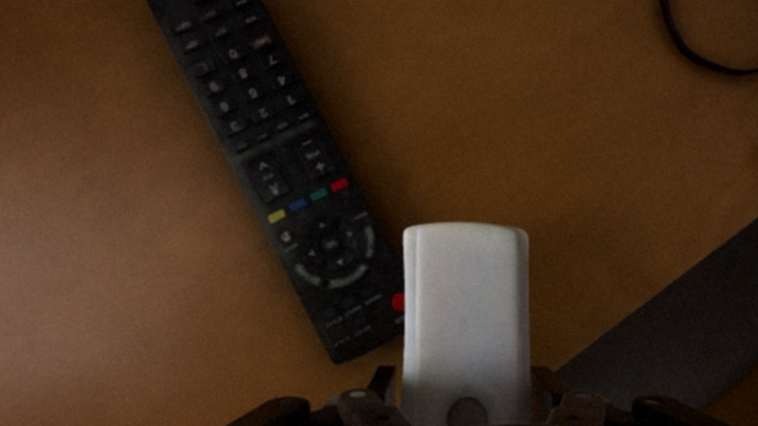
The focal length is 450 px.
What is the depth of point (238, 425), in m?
0.11
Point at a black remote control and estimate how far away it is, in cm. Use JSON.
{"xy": [283, 123], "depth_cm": 21.5}
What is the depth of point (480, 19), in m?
0.26
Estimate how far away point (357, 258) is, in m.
0.21
